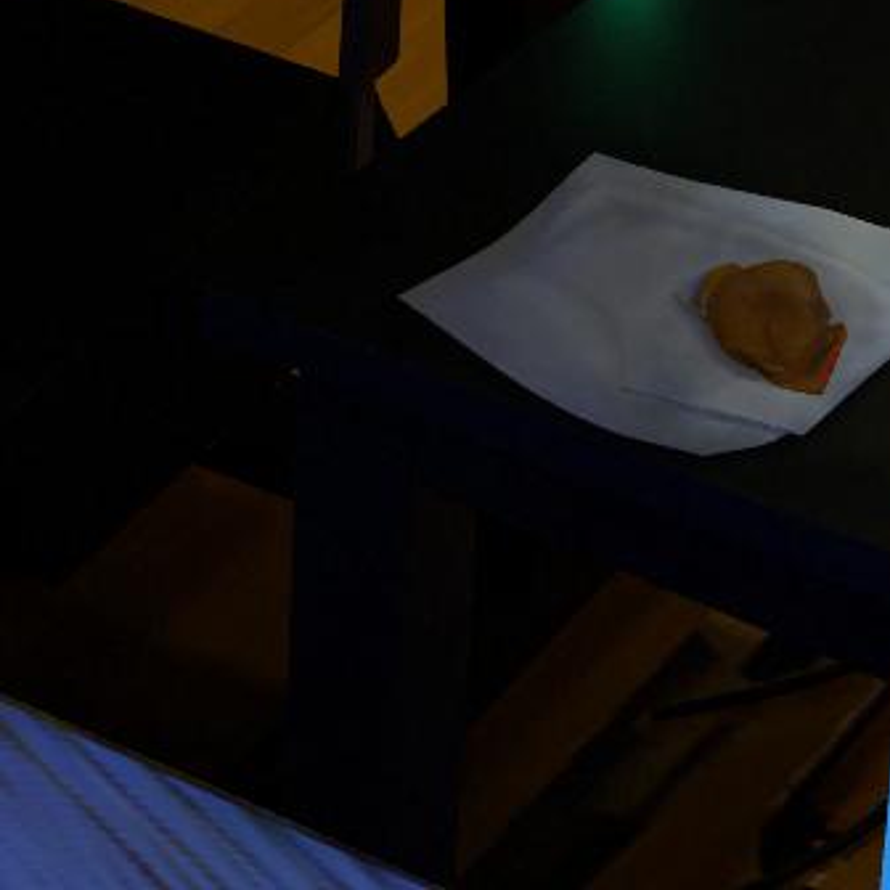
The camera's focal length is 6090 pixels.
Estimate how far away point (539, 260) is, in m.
2.67
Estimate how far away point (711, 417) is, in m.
2.58
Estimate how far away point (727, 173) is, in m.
2.75
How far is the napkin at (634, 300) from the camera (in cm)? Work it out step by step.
Physical size ≈ 19.4 cm
Edges: (465, 259), (887, 362)
Size in pixels = √((887 − 465)² + (362 − 259)²) = 434 px
Distance from the camera = focal length × physical size / size in pixels = 6090 × 19.4 / 434 = 272.2 cm
